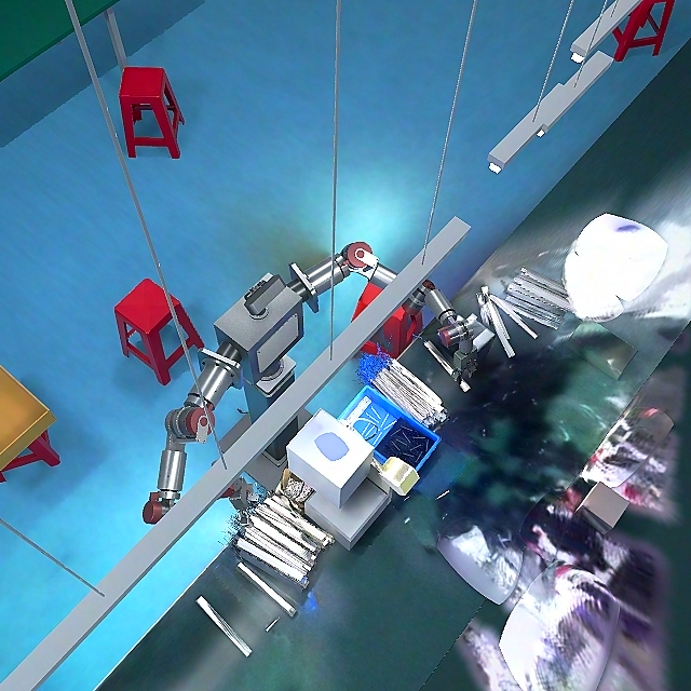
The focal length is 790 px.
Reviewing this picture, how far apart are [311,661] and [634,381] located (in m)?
1.681

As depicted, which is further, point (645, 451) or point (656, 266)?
point (656, 266)

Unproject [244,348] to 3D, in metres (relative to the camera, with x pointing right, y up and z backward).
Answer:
(-0.335, -0.009, -2.613)

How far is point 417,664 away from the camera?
269.6 cm

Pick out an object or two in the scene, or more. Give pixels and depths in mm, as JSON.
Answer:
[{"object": "white bag", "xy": [580, 281], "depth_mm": 3387}, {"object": "pale bag", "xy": [549, 635], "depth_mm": 2704}]

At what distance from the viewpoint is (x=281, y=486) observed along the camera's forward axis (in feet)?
9.659

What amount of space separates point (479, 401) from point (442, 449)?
0.867 ft

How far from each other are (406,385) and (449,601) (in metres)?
0.828

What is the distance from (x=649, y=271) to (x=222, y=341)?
6.307 ft

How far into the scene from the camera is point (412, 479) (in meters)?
2.701

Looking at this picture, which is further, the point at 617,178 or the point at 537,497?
the point at 617,178

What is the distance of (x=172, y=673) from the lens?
2.663 m

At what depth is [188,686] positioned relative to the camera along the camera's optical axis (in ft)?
8.679

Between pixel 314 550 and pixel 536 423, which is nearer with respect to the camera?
pixel 314 550

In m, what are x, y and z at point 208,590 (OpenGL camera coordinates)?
(-0.485, -0.868, -2.791)

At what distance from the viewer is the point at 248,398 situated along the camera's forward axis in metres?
3.264

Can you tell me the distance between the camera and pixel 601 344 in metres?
3.195

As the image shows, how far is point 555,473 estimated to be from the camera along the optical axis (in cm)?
302.5
